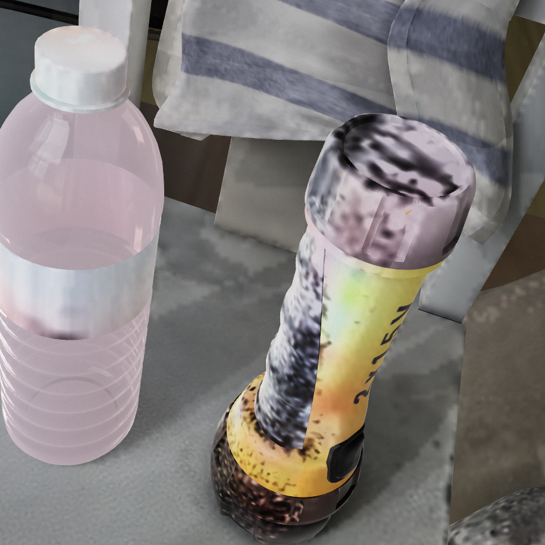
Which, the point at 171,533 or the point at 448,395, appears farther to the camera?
the point at 448,395

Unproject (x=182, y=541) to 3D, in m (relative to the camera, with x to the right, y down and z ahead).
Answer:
(-0.040, 0.119, 0.343)

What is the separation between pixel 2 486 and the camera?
0.346 meters

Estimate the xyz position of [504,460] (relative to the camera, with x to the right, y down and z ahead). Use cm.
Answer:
(18.2, 14.8, 59.3)

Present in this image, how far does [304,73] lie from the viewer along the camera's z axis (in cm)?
37.1

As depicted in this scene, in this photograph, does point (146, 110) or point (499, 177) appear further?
point (146, 110)

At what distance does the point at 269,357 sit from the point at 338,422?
3.7cm

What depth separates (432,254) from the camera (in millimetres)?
229

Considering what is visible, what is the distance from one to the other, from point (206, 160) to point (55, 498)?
4.606 feet

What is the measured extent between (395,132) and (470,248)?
211 mm

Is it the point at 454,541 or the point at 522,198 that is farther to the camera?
the point at 454,541

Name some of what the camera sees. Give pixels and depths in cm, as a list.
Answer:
- flashlight [350,313]: 25.1 cm
- plastic bottle [91,325]: 28.5 cm

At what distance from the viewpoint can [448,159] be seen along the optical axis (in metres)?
0.236

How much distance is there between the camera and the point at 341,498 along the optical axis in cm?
33.7

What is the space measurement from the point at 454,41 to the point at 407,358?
0.619 ft

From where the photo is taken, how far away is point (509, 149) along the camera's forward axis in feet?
1.220

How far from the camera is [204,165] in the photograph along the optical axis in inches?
66.57

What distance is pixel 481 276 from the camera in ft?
1.465
